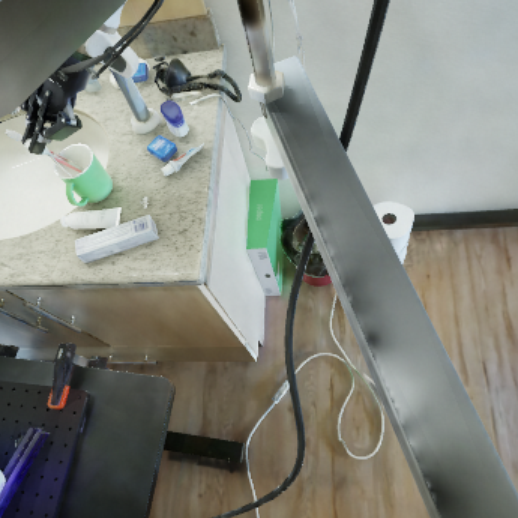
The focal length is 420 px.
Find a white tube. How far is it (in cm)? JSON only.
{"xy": [81, 219], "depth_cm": 78.1}
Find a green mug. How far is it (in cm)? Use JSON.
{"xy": [89, 182], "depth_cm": 76.8}
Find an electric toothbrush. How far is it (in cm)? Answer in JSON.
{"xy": [138, 105], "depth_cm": 82.0}
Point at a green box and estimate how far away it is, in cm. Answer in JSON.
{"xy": [268, 227], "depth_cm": 125.3}
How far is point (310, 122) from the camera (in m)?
0.155
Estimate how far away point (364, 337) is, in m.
0.124
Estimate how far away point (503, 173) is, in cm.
130.2
